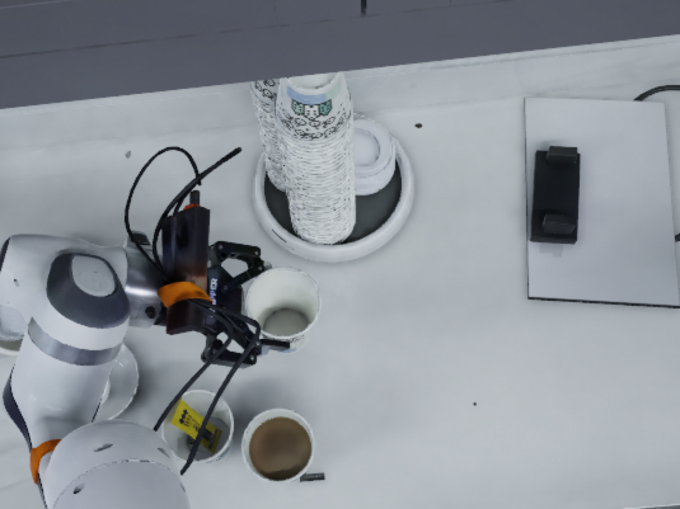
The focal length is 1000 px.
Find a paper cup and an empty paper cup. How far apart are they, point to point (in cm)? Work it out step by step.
Paper cup: pixel (275, 453), depth ~ 121.4 cm
Empty paper cup: pixel (295, 315), depth ~ 126.9 cm
Gap across the image ~ 16.5 cm
Depth gap = 126.9 - 121.4 = 5.5 cm
Total distance = sqrt(gap across the image**2 + depth gap**2) = sqrt(16.5**2 + 5.5**2) = 17.4 cm
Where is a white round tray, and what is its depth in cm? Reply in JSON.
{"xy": [371, 222], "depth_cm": 139.9}
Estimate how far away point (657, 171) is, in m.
1.398
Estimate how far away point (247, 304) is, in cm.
116.6
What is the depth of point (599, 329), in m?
1.328
